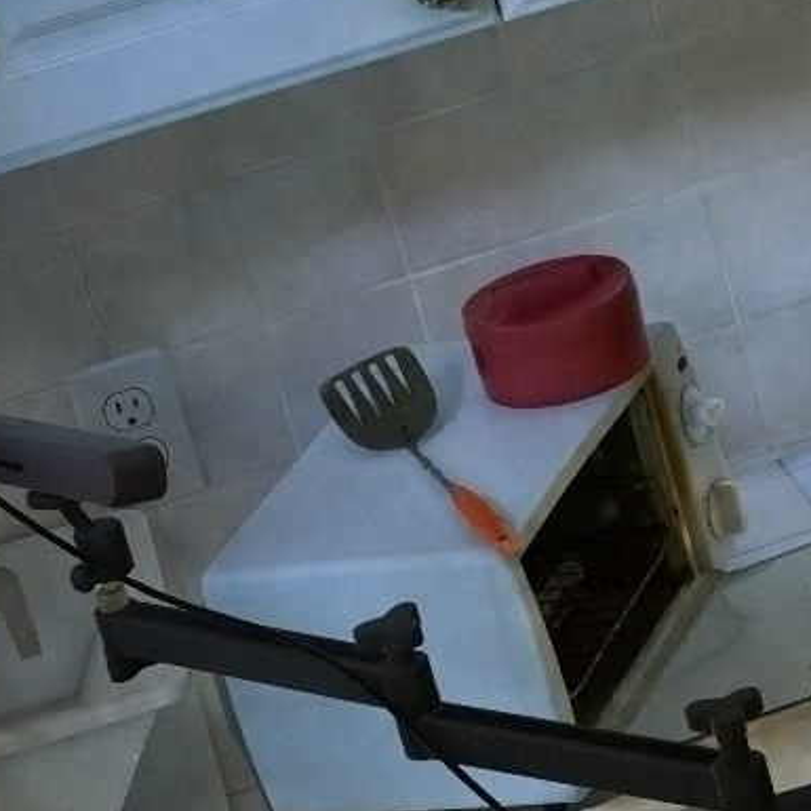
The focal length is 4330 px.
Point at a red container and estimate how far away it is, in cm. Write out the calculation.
Pixel: (533, 346)
Endpoints: (474, 356), (642, 308)
Size in pixels = sqrt((642 - 474)**2 + (356 - 308)**2) = 175 px
Real size ~ 11.8 cm
Depth = focal length * real size / size in pixels = 4330 * 11.8 / 175 = 292.0 cm
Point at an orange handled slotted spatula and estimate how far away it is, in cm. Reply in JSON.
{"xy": [409, 424], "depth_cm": 290.2}
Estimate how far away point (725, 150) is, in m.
3.167
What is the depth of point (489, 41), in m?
3.087
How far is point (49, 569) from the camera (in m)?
3.083
